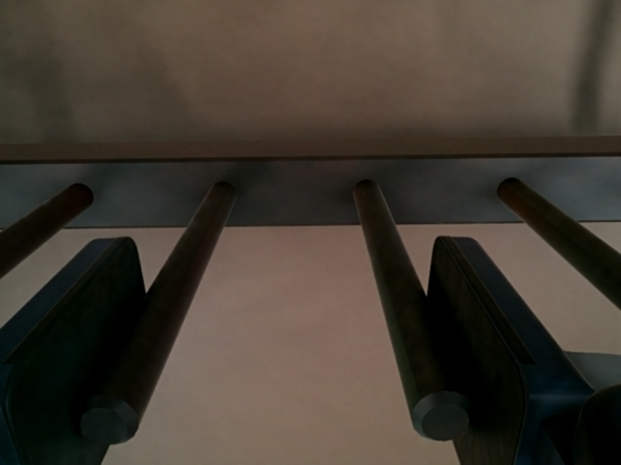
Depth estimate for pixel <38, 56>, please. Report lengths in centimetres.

It's 16.8 centimetres away.

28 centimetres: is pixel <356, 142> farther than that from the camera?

no

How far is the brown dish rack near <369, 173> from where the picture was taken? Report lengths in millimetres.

137 millimetres.

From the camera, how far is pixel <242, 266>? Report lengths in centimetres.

20.0 centimetres or so.

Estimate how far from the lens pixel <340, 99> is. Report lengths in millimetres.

Approximately 174 millimetres.

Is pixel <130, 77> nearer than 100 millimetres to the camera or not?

no

